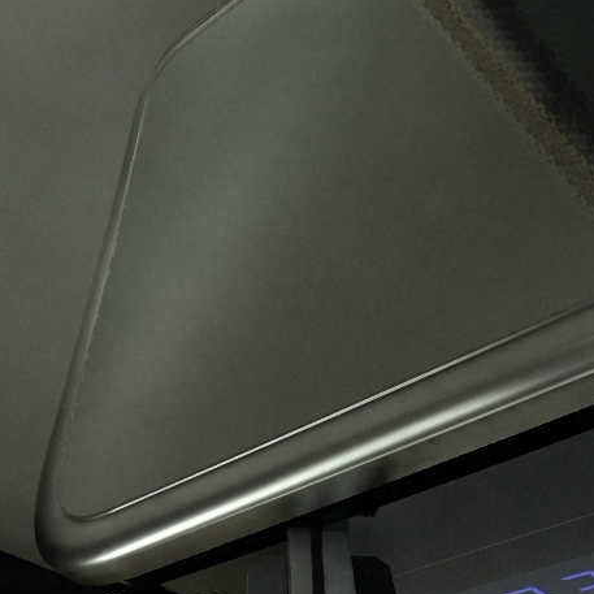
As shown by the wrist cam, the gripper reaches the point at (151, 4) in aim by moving up.
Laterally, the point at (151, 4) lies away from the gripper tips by 7 cm to the left.
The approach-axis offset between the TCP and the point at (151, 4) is 25 cm.
